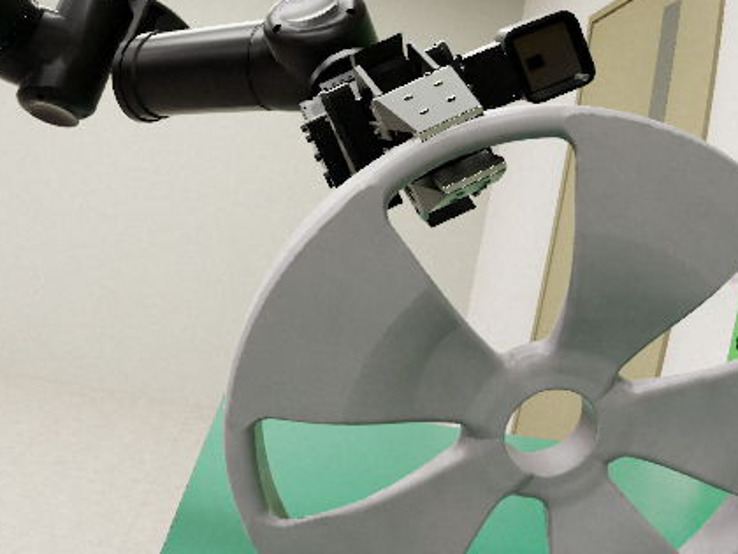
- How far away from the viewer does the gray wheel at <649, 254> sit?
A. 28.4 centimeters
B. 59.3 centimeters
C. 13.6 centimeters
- A. 28.4 centimeters
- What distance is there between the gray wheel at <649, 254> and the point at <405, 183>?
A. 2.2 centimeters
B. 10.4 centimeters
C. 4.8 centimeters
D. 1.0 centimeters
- B. 10.4 centimeters
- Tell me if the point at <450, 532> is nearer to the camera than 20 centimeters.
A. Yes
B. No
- B. No
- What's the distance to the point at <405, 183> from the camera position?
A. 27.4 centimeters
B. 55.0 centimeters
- A. 27.4 centimeters
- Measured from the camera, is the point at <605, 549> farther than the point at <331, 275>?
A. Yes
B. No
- A. Yes
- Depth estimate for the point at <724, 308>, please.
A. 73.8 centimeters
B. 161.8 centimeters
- B. 161.8 centimeters
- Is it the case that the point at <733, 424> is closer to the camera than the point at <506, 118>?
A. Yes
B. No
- B. No
